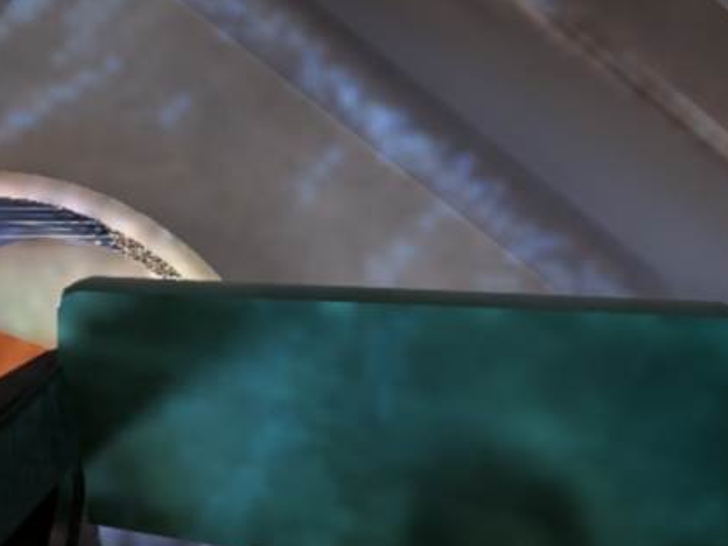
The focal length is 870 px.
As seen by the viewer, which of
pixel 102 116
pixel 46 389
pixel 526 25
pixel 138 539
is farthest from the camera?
pixel 138 539

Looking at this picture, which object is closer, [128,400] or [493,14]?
[128,400]

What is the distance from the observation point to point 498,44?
0.194 meters

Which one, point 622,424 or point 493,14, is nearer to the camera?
point 622,424

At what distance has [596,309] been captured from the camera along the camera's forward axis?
82 mm

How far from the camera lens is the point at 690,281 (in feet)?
0.956

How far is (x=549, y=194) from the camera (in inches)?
12.69

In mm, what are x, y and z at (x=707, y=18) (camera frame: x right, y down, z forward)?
(60, -44, 155)

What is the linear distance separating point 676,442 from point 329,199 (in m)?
0.263

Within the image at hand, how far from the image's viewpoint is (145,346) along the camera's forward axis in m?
0.080

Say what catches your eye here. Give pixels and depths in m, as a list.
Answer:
- green rectangular block (276,452): 0.082 m

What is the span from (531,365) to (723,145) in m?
0.097

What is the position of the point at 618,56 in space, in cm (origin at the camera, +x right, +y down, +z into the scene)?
(4.5, -3.8, 15.6)

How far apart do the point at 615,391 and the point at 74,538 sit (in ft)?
0.171

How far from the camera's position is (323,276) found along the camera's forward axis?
34.6cm

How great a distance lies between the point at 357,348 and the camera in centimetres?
8.1

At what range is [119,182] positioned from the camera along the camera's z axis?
13.29 inches
